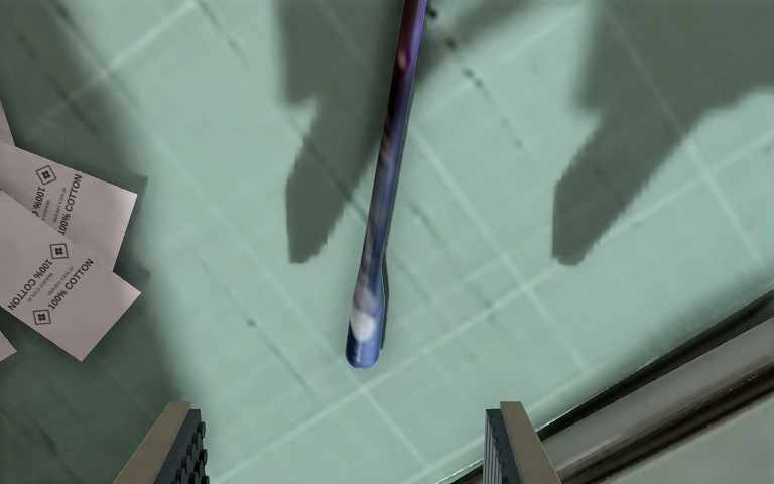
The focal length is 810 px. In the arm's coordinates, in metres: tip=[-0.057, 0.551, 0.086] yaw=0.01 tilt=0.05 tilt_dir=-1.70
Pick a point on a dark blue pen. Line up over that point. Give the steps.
Dark blue pen: pixel (368, 285)
Going straight down, the gripper lands at: (355, 353)
Error right in the image ≈ 0.003 m
Error up in the image ≈ 0.018 m
Image right, in the arm's axes = (cos(yaw), sin(yaw)) = (cos(0.01), sin(0.01)) = (1.000, 0.010)
Image up, in the arm's axes = (-sin(yaw), cos(yaw)) = (-0.010, 1.000)
Move = error right · image right + error up · image up = 0.003 · (1.000, 0.010) + 0.018 · (-0.010, 1.000) = (0.003, 0.018) m
Goal = tip + move = (-0.057, 0.551) + (0.003, 0.018) = (-0.054, 0.569) m
Length of the move = √(0.003² + 0.018²) = 0.018 m
Lined up already (within 0.02 m)? 0.018 < 0.02, so yes
